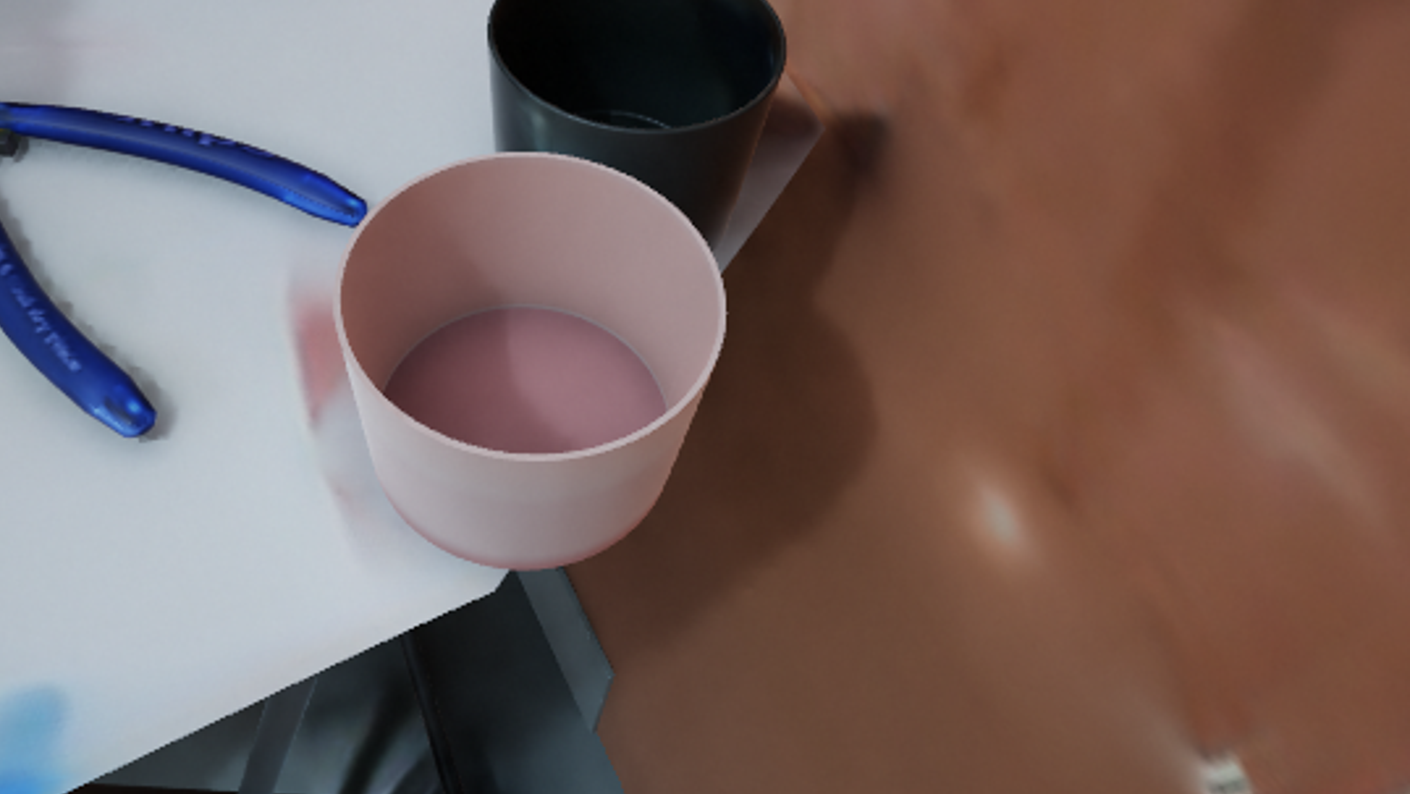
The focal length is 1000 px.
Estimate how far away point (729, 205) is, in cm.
24.3
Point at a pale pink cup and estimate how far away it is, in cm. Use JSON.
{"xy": [494, 284], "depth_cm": 22.8}
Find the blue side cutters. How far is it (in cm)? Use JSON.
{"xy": [43, 341], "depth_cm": 21.1}
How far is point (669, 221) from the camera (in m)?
0.199
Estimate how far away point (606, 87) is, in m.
0.275
